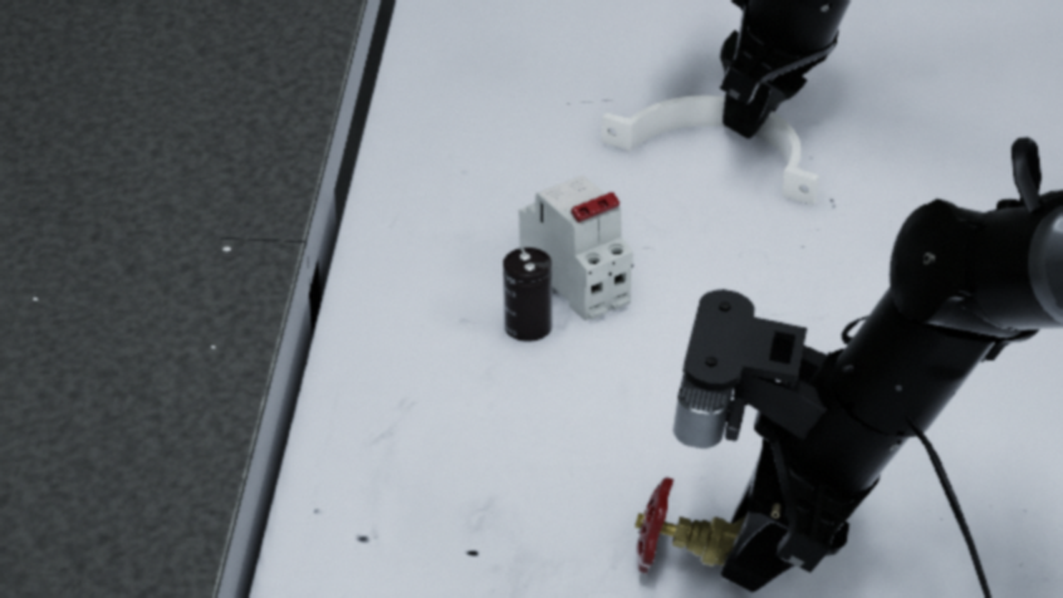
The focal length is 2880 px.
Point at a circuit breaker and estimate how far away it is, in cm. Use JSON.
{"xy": [573, 228], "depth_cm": 166.6}
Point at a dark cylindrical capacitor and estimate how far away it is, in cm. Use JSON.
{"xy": [529, 284], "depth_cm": 165.5}
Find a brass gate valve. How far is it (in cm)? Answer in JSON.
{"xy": [715, 544], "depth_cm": 150.6}
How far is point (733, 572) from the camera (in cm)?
149.8
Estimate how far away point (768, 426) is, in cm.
145.4
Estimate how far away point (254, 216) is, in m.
1.62
